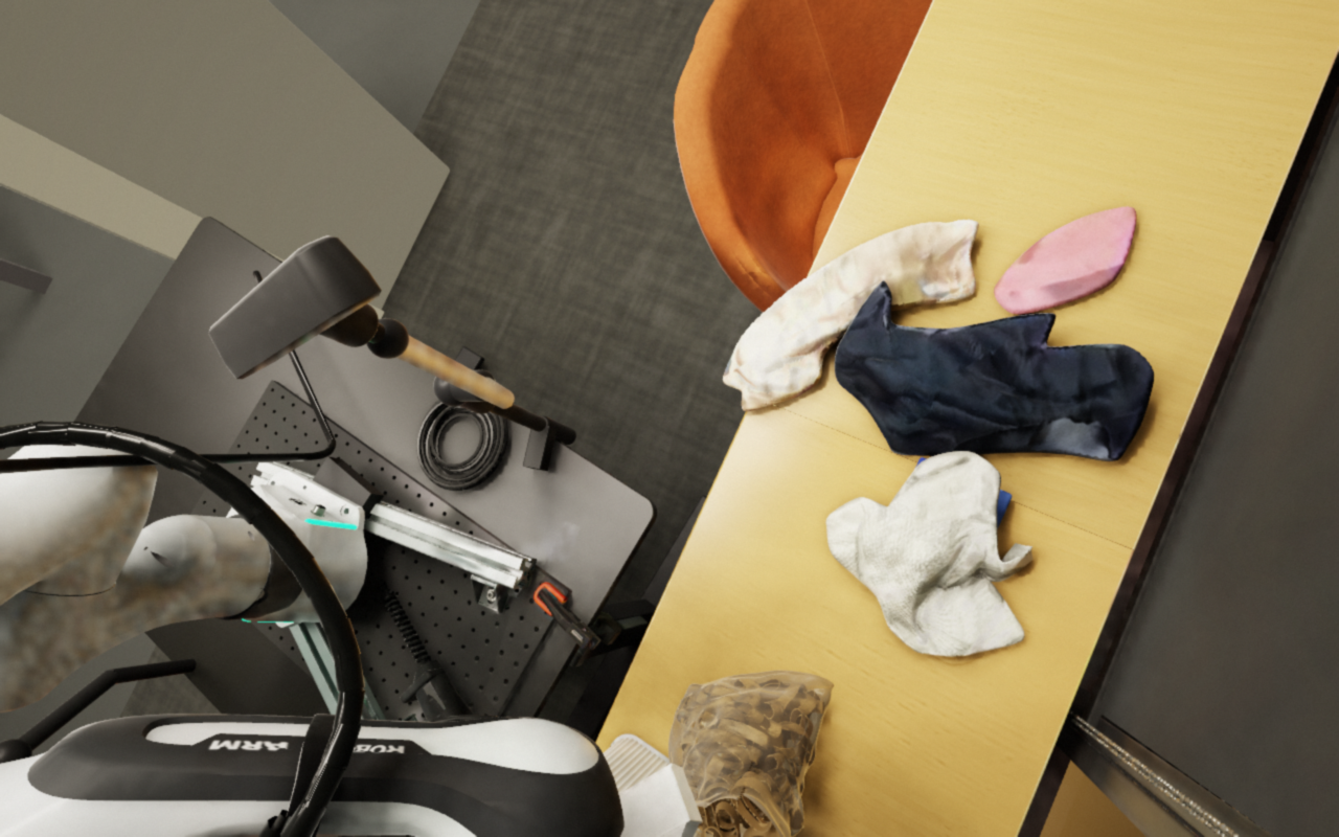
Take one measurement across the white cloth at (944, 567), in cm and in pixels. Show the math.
Real size ≈ 19.8 cm
Opposite edges: (901, 487), (990, 650)
Size in pixels = sqrt((990 - 901)^2 + (650 - 487)^2) = 186 px
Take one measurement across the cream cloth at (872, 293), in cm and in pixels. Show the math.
Real size ≈ 35.5 cm
Opposite edges: (723, 381), (976, 233)
Size in pixels = sqrt((976 - 723)^2 + (381 - 233)^2) = 293 px
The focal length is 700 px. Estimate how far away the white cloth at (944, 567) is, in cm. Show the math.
Depth = focal length * real size / size in pixels = 700 * 19.8 / 186 = 74.5 cm
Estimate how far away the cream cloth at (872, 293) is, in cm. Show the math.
Depth = focal length * real size / size in pixels = 700 * 35.5 / 293 = 84.8 cm
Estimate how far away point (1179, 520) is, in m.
0.80
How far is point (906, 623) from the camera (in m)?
0.79
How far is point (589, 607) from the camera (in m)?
0.89
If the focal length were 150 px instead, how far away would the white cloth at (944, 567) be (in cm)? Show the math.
Depth = focal length * real size / size in pixels = 150 * 19.8 / 186 = 16.0 cm
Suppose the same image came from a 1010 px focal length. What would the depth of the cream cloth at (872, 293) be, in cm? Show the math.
Depth = focal length * real size / size in pixels = 1010 * 35.5 / 293 = 122.4 cm
